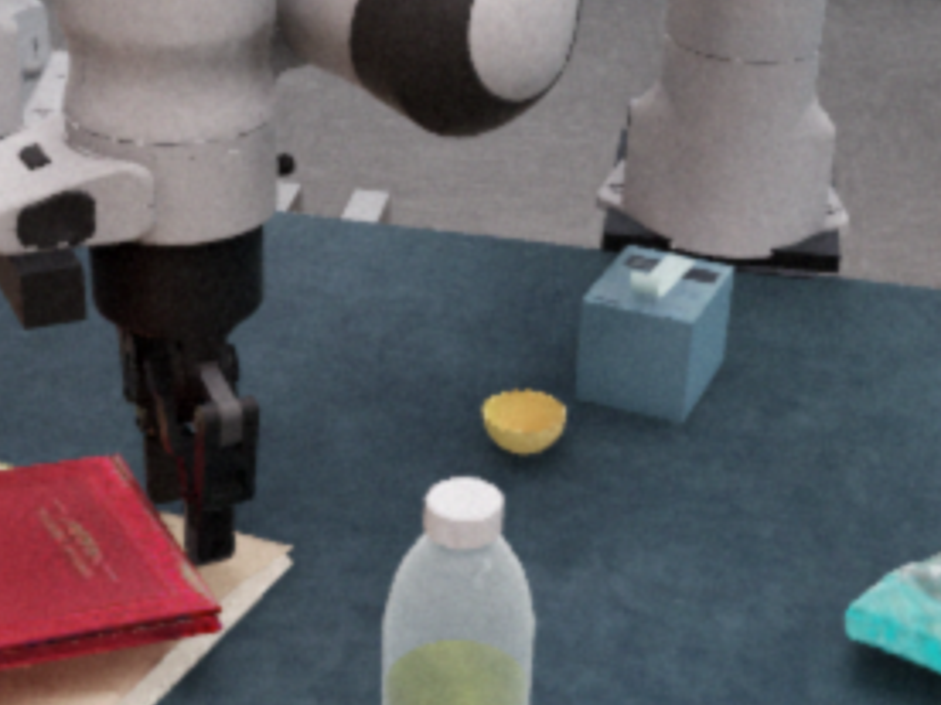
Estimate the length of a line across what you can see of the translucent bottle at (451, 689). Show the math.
True size ≈ 5.9 cm
Edge pixels: (381, 689), (528, 689)
Apparent size = 528 - 381 = 147 px
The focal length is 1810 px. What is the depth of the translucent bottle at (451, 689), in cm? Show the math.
Distance from the camera = focal length * true size / apparent size = 1810 * 5.9 / 147 = 72.6 cm
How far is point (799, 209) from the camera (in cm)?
129.3
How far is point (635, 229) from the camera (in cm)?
128.9
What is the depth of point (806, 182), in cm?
129.0
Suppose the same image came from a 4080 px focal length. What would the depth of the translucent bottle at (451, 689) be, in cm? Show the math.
Distance from the camera = focal length * true size / apparent size = 4080 * 5.9 / 147 = 163.8 cm
